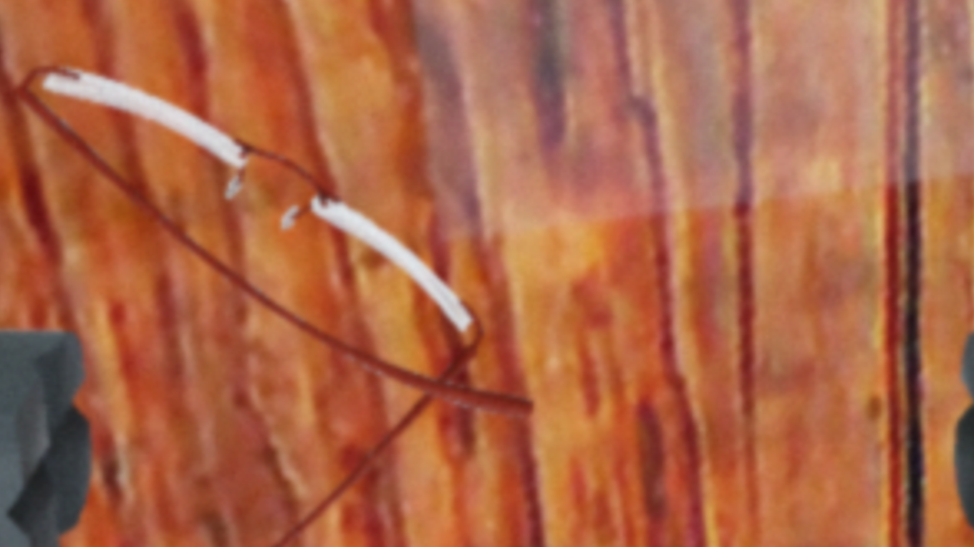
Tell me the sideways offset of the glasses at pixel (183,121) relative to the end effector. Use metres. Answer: left by 0.079 metres
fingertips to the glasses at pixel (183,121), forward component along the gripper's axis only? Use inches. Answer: about 8.1 inches
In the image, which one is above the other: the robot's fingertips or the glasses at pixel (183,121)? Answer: the glasses at pixel (183,121)
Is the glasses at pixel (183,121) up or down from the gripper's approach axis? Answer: down
